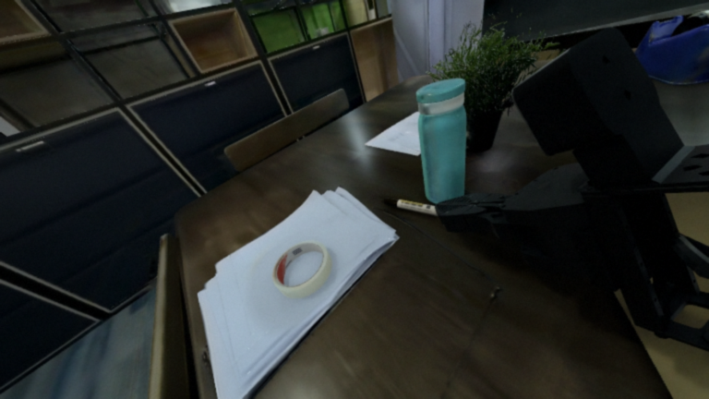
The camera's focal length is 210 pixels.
(1) Which object lies further away from the lens, the green potted plant near (x=476, y=119) or the teal water bottle near (x=448, y=147)?
Solution: green potted plant
(2) what is distance of the masking tape roll near (x=278, y=279) to the camera
Give it in millimeters. Number only.
Solution: 319
(3) in the picture how much farther away the marker near (x=426, y=209) is than pixel (x=534, y=106)
Give it in millimeters. Number only.
Solution: 252
